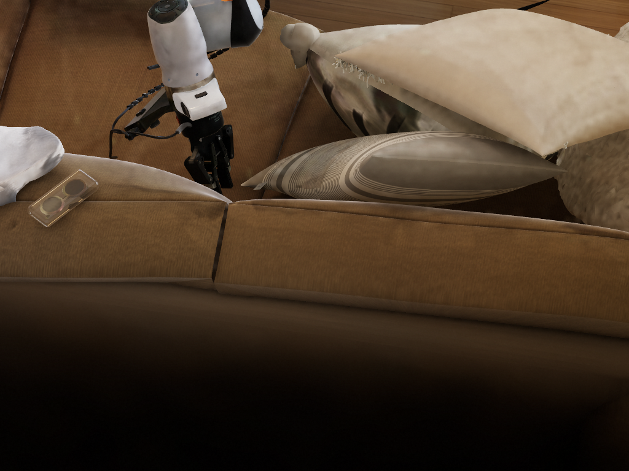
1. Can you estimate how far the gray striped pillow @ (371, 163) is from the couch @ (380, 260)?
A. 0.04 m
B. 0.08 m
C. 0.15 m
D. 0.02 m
C.
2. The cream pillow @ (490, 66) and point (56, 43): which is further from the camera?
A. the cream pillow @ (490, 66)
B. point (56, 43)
B.
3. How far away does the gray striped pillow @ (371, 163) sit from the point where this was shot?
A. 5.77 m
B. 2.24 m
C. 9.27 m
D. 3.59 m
D.
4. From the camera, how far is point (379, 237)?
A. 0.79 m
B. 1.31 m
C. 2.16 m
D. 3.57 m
D.
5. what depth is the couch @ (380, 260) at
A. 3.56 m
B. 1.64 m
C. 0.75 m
A.
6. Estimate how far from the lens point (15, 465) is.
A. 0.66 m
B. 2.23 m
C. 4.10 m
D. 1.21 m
C.
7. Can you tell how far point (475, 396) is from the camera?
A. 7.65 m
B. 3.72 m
B.
